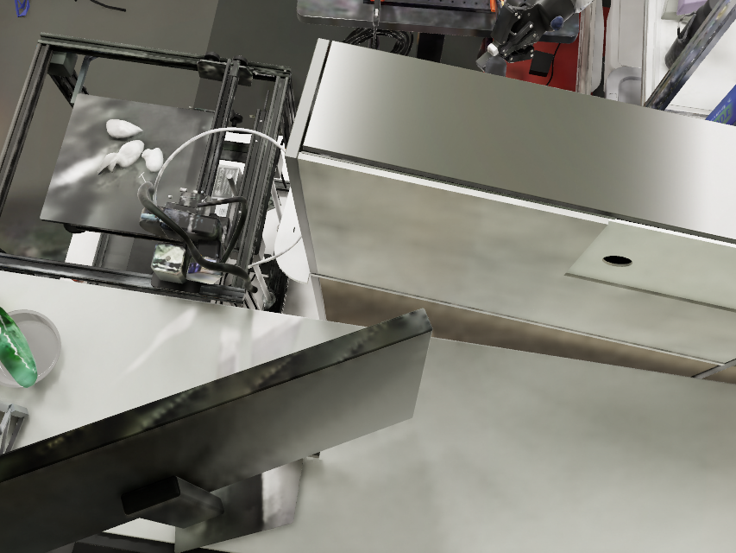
| the spot at x=661, y=295 depth (from camera) | 853 mm |
| the large screen @ x=41, y=495 or the spot at x=676, y=441 farther away | The spot at x=676, y=441 |
| distance from camera to the spot at x=260, y=435 | 761 mm |
